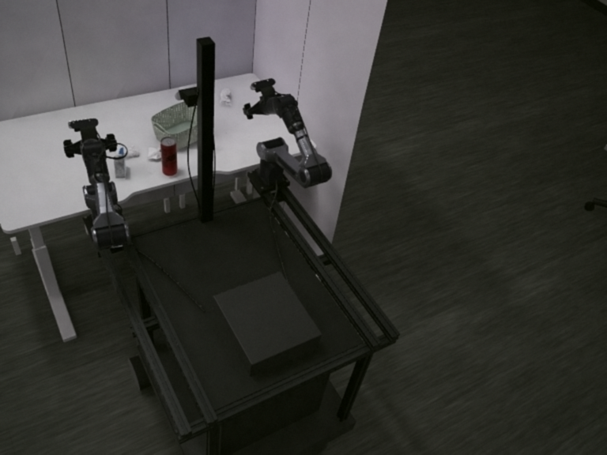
Q1. I want to know how far pixel (x=399, y=194) is from the camera. (in feet)
A1. 11 ft or so.

Q2. The soda can at (x=167, y=159) is how far from the camera in feet?
A2. Approximately 7 ft.

Q3. Which has the lower depth value, pixel (x=225, y=347) or pixel (x=230, y=64)?
A3. pixel (x=225, y=347)

